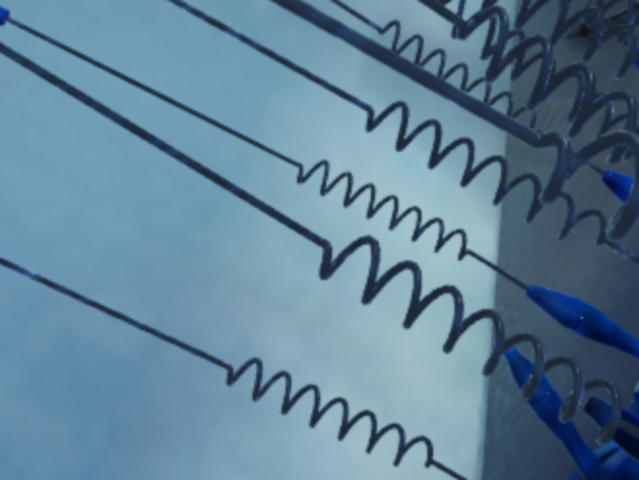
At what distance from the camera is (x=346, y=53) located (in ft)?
2.198

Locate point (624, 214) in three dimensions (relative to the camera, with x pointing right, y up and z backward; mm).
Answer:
(29, 2, -88)

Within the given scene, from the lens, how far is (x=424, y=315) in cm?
50.1

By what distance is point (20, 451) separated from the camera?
333 mm

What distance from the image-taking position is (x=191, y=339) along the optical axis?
41.1 centimetres

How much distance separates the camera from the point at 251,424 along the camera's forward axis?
39.3cm

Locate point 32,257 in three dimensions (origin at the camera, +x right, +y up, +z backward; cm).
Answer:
(-13.2, -0.8, -40.0)

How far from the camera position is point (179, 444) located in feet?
1.210

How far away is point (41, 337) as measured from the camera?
1.223 feet

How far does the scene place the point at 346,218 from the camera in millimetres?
530

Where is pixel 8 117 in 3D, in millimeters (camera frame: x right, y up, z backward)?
(-163, 64, -456)

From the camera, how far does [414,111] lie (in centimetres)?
65.6
